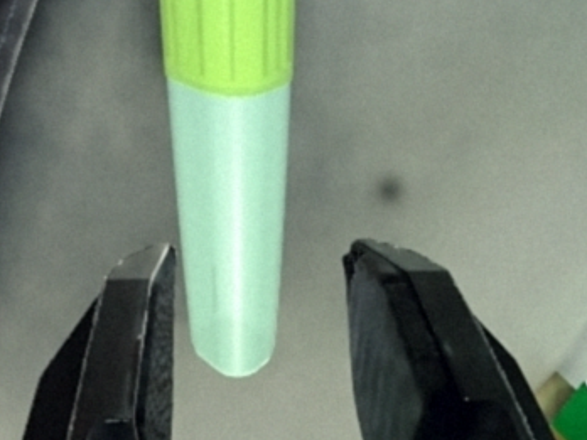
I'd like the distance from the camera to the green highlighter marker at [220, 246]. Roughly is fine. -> Maybe 11cm.
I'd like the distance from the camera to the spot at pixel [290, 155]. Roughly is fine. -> Maybe 14cm.
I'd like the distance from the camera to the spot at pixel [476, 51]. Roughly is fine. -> Maybe 16cm.
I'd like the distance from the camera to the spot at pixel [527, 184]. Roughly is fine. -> Maybe 22cm.
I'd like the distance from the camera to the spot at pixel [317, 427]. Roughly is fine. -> Maybe 23cm.
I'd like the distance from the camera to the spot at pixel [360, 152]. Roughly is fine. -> Maybe 15cm.
